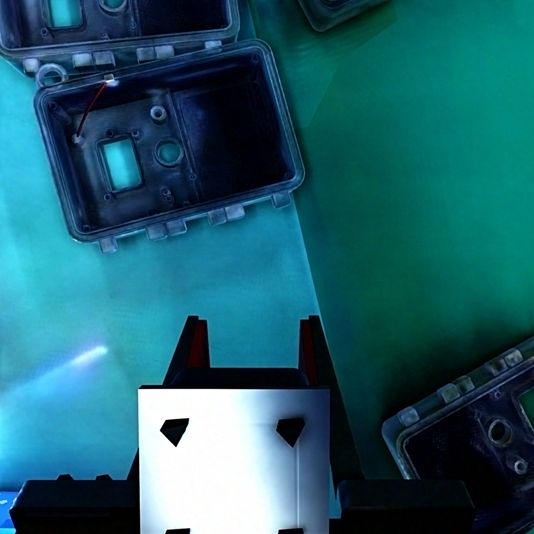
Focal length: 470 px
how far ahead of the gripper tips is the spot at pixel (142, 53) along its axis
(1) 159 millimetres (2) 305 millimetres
(1) 159 millimetres
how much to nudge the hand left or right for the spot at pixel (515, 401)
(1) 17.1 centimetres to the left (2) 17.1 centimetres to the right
(2) 17.1 centimetres to the right
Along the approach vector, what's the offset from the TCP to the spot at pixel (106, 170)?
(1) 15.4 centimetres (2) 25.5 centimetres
(1) 15.4 centimetres
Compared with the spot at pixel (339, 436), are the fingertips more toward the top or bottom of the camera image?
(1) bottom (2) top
(2) top
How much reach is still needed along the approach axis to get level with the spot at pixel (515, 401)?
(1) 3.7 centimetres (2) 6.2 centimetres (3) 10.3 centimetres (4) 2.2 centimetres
(3) 10.3 centimetres
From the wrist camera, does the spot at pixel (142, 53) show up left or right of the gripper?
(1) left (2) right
(1) left
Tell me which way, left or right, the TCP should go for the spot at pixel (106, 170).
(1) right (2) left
(2) left
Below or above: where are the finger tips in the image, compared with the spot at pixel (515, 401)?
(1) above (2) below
(1) above
